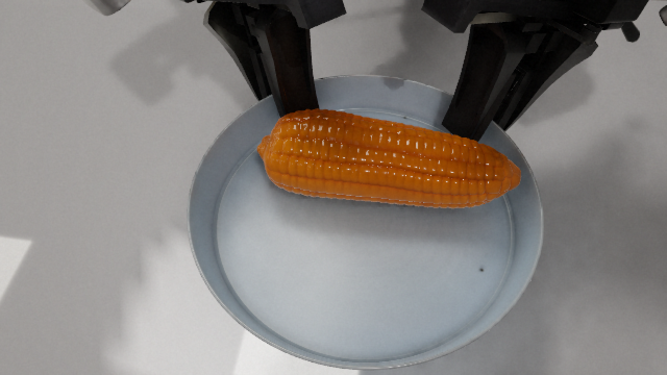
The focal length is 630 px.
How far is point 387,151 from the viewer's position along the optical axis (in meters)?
0.310

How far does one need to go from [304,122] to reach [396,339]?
0.376ft

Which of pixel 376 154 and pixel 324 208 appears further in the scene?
pixel 324 208

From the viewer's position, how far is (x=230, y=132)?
348 mm

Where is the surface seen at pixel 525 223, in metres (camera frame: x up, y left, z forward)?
(-0.018, -0.098, 0.319)

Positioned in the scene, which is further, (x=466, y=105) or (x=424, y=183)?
(x=466, y=105)

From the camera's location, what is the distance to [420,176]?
0.307 metres

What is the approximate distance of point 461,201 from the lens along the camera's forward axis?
0.313 metres

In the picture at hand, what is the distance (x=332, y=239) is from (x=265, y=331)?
63 millimetres

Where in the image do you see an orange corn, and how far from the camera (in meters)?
(380,167), 0.308 meters

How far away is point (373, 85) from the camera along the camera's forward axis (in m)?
0.372

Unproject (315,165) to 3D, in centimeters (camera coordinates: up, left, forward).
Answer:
(1.1, 0.9, 30.9)

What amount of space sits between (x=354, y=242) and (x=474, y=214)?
0.066 meters

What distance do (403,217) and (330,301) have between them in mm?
62

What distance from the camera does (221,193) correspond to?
1.128 ft

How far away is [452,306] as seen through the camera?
11.89 inches

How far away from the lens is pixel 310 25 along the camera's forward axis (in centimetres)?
27.1

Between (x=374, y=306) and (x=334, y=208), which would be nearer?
(x=374, y=306)
